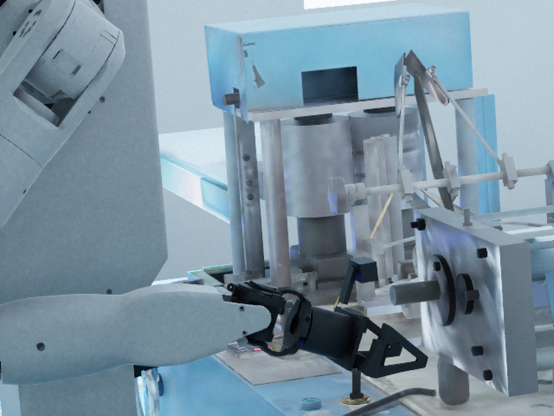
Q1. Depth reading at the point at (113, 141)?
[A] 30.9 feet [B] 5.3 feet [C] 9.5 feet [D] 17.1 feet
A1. [C] 9.5 feet

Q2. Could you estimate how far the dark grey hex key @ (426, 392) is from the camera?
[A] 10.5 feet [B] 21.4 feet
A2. [A] 10.5 feet

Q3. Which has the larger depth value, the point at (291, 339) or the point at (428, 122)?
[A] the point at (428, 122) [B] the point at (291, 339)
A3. [A] the point at (428, 122)

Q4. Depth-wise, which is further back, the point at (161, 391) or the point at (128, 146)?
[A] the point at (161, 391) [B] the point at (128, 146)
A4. [A] the point at (161, 391)

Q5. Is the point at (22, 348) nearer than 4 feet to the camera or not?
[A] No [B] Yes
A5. [A] No

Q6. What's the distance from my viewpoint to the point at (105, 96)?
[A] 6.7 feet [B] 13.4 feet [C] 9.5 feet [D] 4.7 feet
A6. [C] 9.5 feet

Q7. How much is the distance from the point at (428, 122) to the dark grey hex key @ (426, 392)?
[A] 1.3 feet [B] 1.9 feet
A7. [B] 1.9 feet

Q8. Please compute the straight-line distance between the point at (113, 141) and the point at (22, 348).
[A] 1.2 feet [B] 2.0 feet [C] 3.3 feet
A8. [A] 1.2 feet

